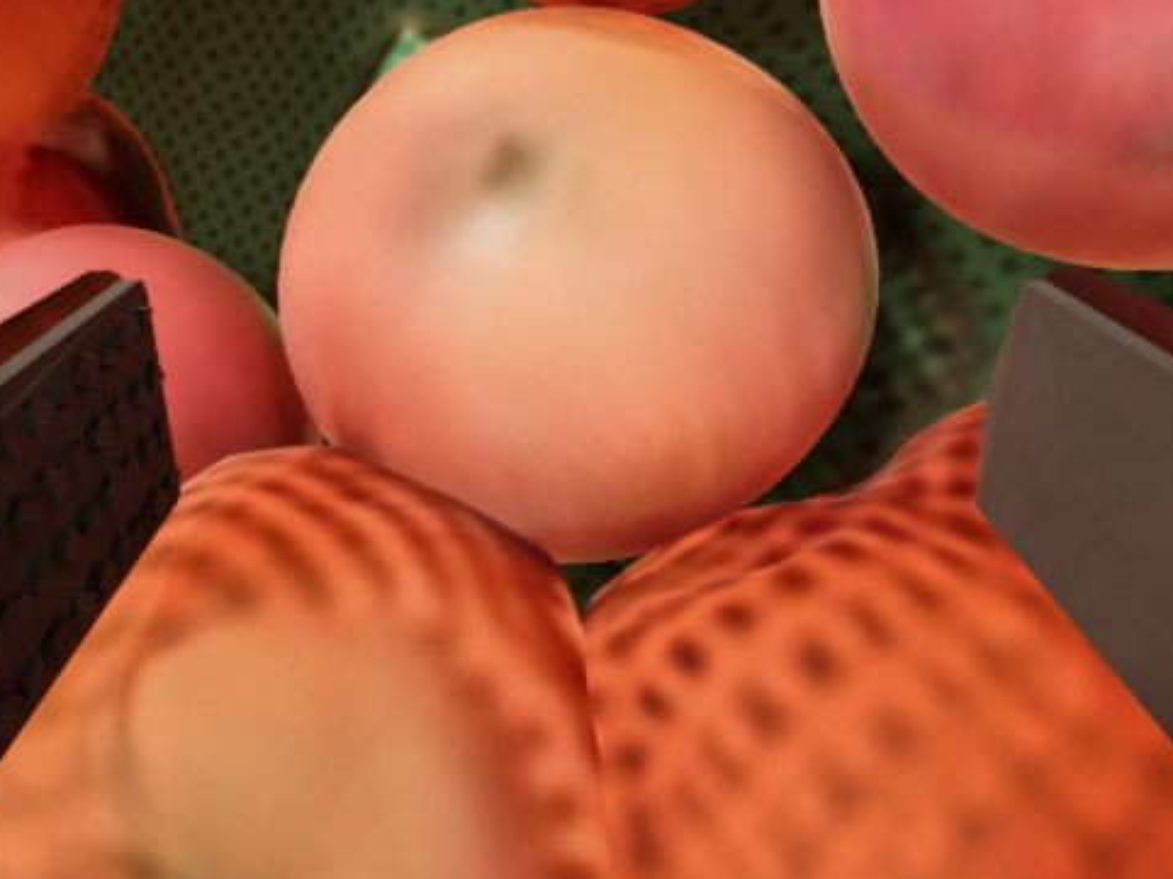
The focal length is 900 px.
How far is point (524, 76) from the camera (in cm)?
11.1
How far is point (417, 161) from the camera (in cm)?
10.9
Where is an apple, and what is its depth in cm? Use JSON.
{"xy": [609, 208], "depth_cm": 10.1}
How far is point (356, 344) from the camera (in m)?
0.110
